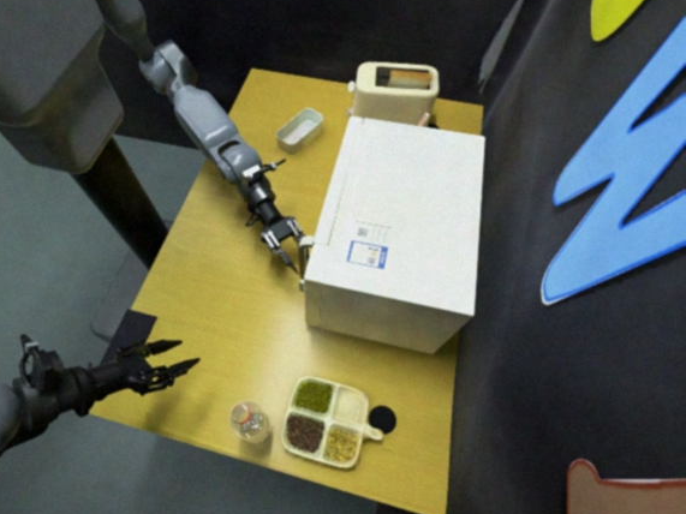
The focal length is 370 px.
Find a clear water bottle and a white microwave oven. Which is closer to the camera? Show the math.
Clear water bottle: pixel (246, 422), depth ≈ 61.3 cm
White microwave oven: pixel (407, 226), depth ≈ 70.1 cm
Comparison: 61.3 < 70.1
Answer: clear water bottle
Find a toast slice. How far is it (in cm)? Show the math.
Location: (413, 83)
Opposite edges: (389, 78), (431, 81)
Size in pixels = sqrt((431 - 389)^2 + (81 - 78)^2) = 42 px
Physical size ≈ 11.1 cm
Distance = focal length * physical size / size in pixels = 370 * 11.1 / 42 = 97.8 cm
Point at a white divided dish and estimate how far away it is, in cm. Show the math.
Location: (350, 419)
Opposite edges: (287, 410), (381, 437)
Size in pixels = sqrt((381 - 287)^2 + (437 - 410)^2) = 98 px
Physical size ≈ 20.2 cm
Distance = focal length * physical size / size in pixels = 370 * 20.2 / 98 = 76.3 cm
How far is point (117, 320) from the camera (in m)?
1.427
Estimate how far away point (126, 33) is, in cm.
81.0
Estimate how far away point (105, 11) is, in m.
0.761
